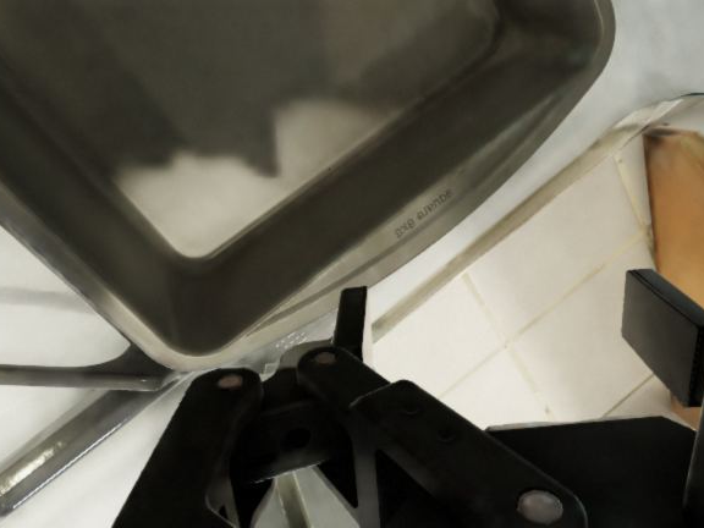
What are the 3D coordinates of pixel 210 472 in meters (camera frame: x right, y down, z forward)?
(-0.022, 0.032, 0.090)

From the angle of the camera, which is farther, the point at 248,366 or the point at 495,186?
the point at 248,366

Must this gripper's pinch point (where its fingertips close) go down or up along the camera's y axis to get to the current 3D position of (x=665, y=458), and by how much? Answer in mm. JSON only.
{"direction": "down", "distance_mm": 20}

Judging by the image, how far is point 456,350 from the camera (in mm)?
330

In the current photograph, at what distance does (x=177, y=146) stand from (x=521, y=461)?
0.191m

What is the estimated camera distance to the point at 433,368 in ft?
1.080

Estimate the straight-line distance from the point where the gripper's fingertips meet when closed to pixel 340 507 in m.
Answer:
0.116

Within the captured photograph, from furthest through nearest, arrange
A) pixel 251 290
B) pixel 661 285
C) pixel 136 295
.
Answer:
pixel 251 290 > pixel 136 295 > pixel 661 285

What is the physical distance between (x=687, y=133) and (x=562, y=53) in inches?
4.45

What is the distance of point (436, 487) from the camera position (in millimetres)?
79

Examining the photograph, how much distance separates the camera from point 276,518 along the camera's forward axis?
22.0 cm

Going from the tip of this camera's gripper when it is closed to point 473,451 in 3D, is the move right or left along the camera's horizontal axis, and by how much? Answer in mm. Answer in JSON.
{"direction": "left", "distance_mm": 24}

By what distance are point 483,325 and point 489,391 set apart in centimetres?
4.8

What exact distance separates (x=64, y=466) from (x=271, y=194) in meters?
0.164

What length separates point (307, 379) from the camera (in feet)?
0.370

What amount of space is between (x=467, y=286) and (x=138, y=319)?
0.593 ft

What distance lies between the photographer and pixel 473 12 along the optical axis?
0.248 m

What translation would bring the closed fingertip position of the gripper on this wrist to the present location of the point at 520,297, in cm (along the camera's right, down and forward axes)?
(5.7, 1.0, 16.2)

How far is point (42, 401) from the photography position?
29.7 cm

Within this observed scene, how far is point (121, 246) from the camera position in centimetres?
21.1

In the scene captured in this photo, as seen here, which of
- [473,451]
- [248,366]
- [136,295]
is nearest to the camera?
[473,451]

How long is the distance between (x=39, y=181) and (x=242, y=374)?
116 millimetres

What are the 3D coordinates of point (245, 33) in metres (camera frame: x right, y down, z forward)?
(-0.041, -0.088, 0.223)

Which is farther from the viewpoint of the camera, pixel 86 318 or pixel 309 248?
pixel 86 318

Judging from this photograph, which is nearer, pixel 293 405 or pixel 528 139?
pixel 293 405

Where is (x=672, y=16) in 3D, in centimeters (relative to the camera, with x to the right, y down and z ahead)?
(16.4, -12.6, 28.0)

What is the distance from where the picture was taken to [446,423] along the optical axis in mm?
87
